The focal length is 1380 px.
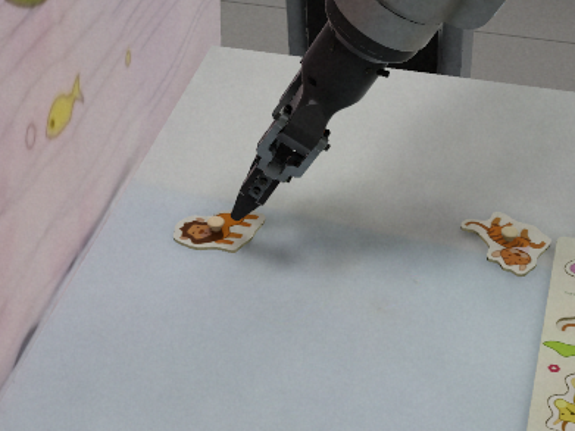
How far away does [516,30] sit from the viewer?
2.837 m

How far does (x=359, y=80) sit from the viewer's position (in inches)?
35.55

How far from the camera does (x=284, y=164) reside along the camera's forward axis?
955 millimetres

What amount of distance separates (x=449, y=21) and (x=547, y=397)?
24.8 cm

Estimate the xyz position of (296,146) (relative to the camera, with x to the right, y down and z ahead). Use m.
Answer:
(0.006, -0.046, 0.924)

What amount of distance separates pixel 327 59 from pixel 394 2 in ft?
0.241

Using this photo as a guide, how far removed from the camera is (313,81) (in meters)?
0.915

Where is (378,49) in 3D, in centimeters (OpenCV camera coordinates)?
(5.8, -10.5, 87.1)

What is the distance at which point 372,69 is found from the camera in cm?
89.9

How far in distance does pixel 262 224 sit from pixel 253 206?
0.054 metres

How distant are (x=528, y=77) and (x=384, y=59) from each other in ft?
6.090

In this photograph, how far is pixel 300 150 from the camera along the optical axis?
929mm

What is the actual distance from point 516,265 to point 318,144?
7.36 inches

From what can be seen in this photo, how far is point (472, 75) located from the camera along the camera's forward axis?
8.812 feet

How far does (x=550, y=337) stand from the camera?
0.929 metres

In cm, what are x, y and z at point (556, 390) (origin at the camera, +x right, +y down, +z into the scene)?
(17.3, 11.2, 88.7)

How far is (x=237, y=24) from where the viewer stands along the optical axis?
9.370ft
